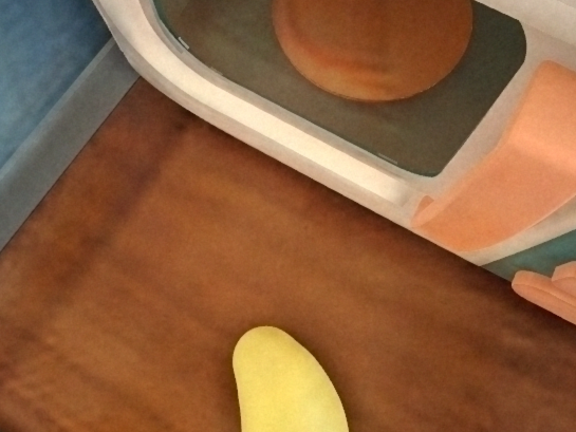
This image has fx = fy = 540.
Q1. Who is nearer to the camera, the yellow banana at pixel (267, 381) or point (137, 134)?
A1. The yellow banana at pixel (267, 381)

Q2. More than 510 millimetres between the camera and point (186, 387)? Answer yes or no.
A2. No

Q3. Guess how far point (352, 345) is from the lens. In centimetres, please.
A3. ~20.7 centimetres

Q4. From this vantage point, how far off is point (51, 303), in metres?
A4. ~0.213 metres

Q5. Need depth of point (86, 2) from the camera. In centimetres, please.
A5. ~21.4 centimetres

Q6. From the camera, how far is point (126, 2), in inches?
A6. ~6.7 inches

